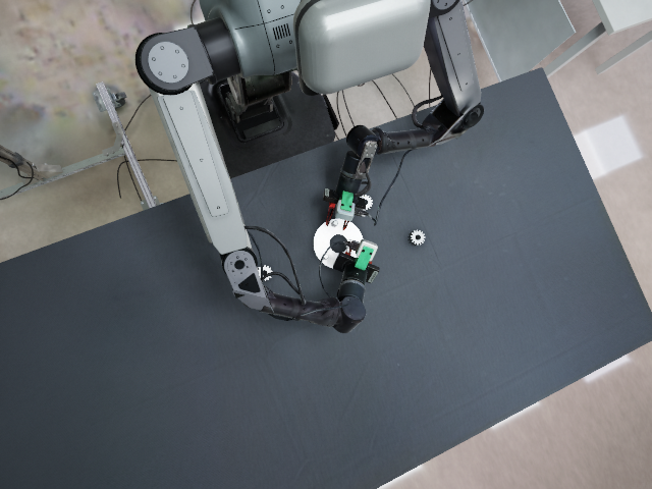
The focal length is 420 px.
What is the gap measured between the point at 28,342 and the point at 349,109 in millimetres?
1691

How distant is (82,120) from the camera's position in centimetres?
194.5

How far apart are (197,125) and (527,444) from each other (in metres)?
2.191

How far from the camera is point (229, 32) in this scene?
2.137ft

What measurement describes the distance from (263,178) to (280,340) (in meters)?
0.431

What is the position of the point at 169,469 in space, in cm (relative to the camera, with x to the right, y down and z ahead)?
(-37.8, 54.2, 101.3)

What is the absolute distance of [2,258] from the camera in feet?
5.999

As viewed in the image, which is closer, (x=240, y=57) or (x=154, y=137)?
(x=240, y=57)

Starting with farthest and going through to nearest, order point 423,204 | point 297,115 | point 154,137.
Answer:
point 154,137, point 297,115, point 423,204

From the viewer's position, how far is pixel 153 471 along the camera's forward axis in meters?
1.007

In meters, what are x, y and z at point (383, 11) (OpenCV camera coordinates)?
(0.070, -0.283, 0.510)

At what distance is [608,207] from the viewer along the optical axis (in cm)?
230.1

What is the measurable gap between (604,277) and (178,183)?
5.676ft

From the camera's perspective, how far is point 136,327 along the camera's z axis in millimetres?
1039

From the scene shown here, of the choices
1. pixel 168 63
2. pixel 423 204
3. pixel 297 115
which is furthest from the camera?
pixel 297 115

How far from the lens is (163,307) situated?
1054 millimetres

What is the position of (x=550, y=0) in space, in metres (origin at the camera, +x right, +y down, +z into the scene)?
(0.776, -0.843, 1.449)

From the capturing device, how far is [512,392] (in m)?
1.162

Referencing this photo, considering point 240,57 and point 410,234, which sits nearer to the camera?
point 240,57

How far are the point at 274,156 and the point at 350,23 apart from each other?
1261mm

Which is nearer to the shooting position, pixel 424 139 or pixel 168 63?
pixel 168 63

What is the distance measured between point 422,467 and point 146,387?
149.2cm

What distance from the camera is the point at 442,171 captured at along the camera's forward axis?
3.965 feet
